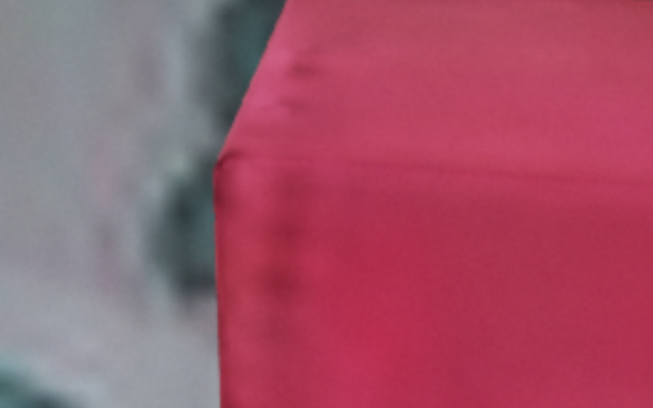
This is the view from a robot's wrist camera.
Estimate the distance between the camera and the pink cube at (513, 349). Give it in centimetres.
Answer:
Roughly 15.6 centimetres.
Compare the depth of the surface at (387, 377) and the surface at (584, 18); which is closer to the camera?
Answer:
It looks like the surface at (387, 377) is nearer.
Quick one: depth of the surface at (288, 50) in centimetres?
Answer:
Somewhere near 18.1 centimetres.
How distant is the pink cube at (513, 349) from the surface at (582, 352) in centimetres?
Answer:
Roughly 0.7 centimetres.
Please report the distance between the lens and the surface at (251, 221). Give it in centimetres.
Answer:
About 15.2 centimetres.
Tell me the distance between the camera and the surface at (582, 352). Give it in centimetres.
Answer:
Estimated at 15.5 centimetres.
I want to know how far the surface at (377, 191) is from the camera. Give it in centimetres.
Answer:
It's 14.9 centimetres away.
